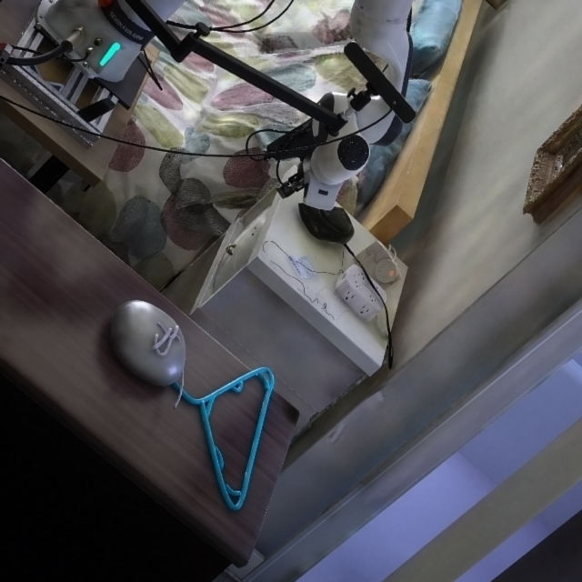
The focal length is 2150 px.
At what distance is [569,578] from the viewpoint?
3472 millimetres

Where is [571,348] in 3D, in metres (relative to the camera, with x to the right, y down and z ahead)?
(0.585, 0.120, 4.481)

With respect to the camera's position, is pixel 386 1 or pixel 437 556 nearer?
pixel 437 556

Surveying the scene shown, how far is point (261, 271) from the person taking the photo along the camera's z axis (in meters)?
4.477

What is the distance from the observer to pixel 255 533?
362.2 centimetres

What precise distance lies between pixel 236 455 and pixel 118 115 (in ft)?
3.102

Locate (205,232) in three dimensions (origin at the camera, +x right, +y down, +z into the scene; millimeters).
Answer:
(-200, -138, 5048)

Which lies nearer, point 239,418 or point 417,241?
point 239,418

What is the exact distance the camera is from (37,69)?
13.766 ft

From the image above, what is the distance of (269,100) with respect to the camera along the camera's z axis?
5.305 m

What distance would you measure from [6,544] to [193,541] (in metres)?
0.329

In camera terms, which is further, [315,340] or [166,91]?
[166,91]

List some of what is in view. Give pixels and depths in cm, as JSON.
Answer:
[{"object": "black power cable", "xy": [390, 348], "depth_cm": 463.3}, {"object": "flat square packet", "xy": [300, 270], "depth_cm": 454.6}, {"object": "white power strip", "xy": [355, 293], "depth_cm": 458.1}, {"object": "blue clothes hanger", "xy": [256, 437], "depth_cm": 379.9}]

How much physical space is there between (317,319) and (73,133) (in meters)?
0.684

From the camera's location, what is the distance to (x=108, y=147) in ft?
14.015

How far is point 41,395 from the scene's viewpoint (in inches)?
136.81

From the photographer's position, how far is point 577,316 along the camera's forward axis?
174.85 inches

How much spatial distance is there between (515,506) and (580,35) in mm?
2169
